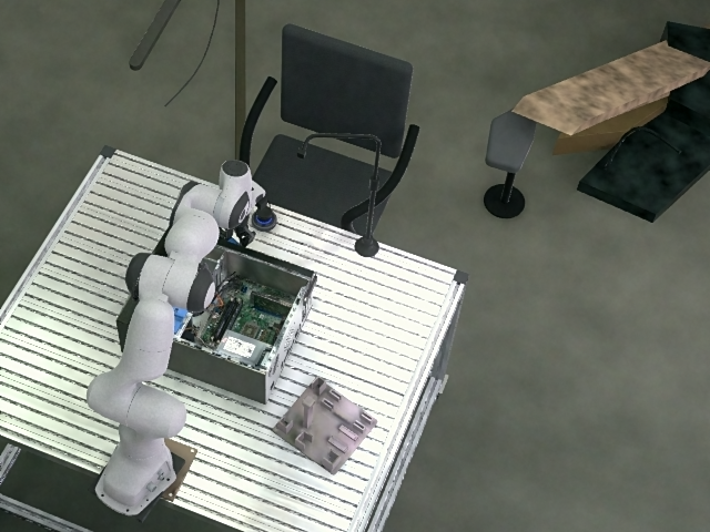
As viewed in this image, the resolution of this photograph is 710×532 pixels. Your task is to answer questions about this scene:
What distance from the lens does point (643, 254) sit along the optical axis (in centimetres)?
498.3

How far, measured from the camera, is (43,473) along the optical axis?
435.9cm

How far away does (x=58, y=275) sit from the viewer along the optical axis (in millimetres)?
3900

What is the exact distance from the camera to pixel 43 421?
11.940ft

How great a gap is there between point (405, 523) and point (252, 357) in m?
1.044

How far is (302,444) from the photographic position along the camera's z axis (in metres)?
3.603

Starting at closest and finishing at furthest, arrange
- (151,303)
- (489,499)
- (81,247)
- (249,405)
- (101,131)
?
(151,303)
(249,405)
(81,247)
(489,499)
(101,131)

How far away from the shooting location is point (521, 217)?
504.3 cm

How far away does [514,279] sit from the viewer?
488.6 centimetres

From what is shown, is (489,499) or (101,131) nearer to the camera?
(489,499)

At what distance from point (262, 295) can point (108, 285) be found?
47.3 cm

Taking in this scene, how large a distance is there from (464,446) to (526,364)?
401 mm

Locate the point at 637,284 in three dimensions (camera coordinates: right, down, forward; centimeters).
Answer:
(104.1, 6.8, 490.7)

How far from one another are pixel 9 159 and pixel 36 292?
4.397 feet

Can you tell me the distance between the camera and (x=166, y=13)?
5.471 meters

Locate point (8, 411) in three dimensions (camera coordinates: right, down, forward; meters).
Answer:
(-0.951, 0.400, 3.649)

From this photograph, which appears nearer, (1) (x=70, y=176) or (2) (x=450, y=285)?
(2) (x=450, y=285)
